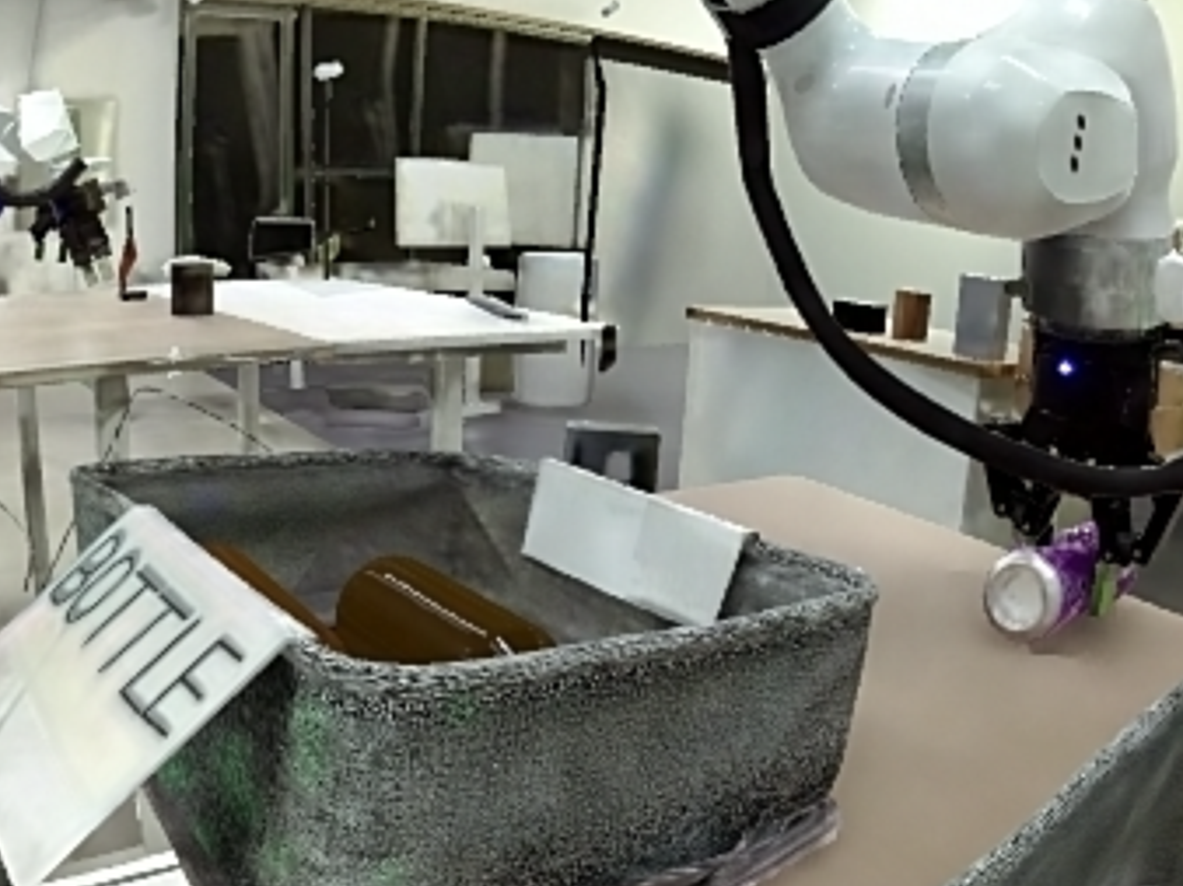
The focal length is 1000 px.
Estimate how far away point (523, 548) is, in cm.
49.3
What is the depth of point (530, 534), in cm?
48.8
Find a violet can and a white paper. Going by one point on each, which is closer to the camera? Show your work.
Violet can: pixel (1027, 583), depth: about 49.6 cm
White paper: pixel (694, 579), depth: about 39.9 cm
Comparison: 39.9 < 49.6
Closer: white paper
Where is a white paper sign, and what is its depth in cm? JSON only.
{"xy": [89, 649], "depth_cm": 26.5}
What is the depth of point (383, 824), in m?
0.228
